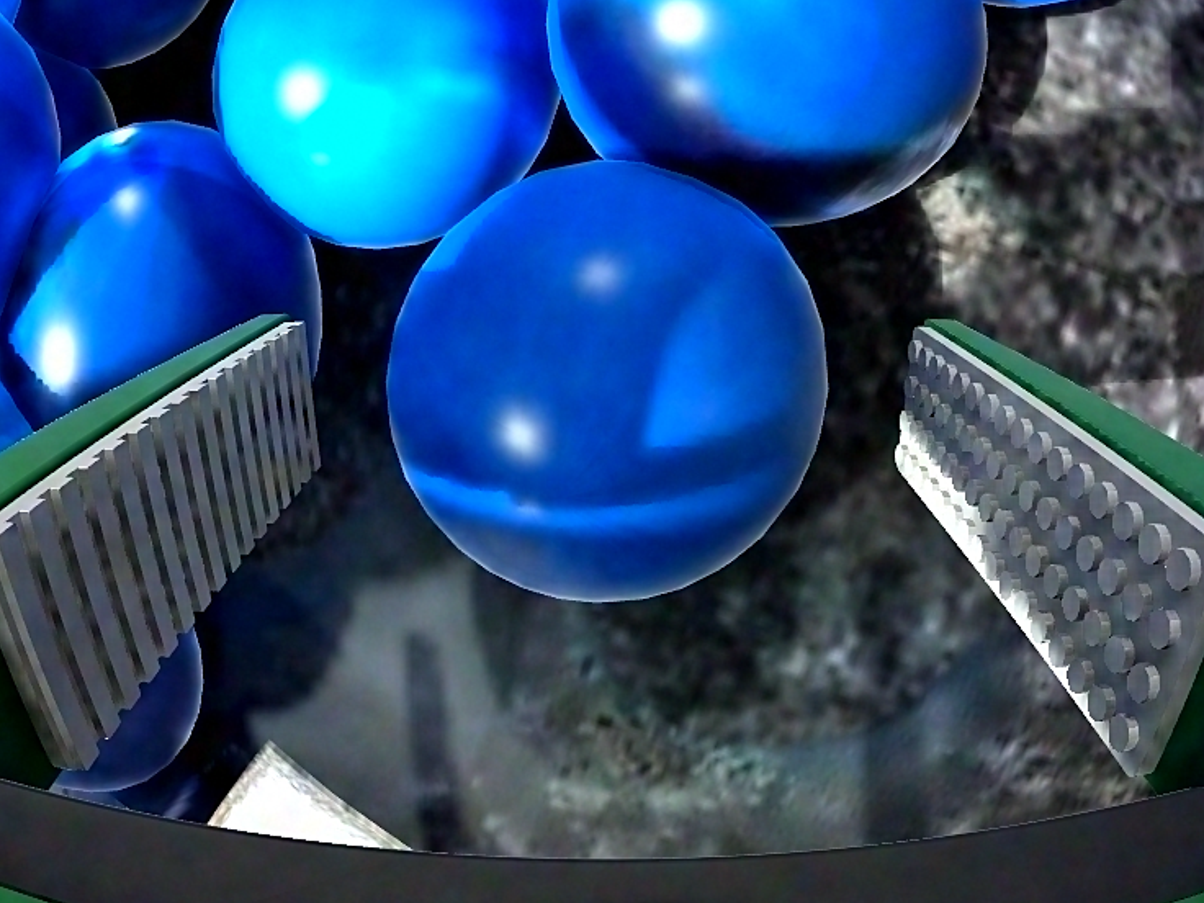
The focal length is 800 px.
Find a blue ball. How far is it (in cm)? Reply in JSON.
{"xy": [638, 357], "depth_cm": 9.0}
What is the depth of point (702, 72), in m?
0.091
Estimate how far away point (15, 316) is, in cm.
9.9
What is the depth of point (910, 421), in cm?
10.9
